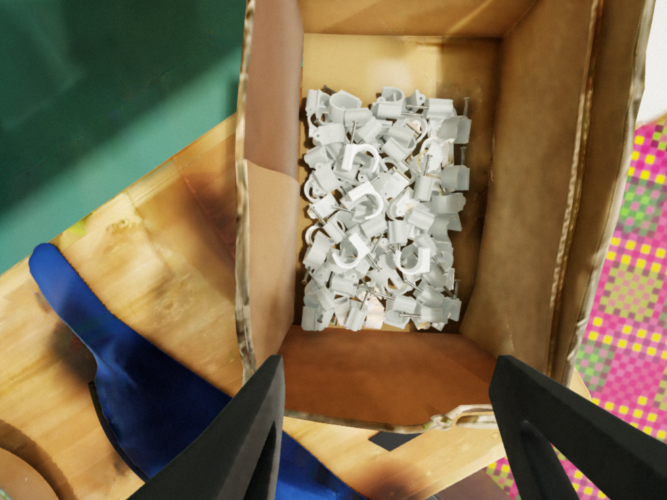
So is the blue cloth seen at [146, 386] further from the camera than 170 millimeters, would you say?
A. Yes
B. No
A. Yes
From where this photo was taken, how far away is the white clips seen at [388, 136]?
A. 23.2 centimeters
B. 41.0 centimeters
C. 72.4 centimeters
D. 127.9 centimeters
A. 23.2 centimeters
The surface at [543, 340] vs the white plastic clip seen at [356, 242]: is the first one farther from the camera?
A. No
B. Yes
A. No
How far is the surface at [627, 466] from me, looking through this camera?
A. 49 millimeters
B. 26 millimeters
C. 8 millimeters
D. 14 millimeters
A. 49 millimeters
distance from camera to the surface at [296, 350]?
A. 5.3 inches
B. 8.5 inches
B. 8.5 inches
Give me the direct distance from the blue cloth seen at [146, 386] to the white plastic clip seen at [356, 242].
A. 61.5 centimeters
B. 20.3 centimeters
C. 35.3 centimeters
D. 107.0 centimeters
B. 20.3 centimeters
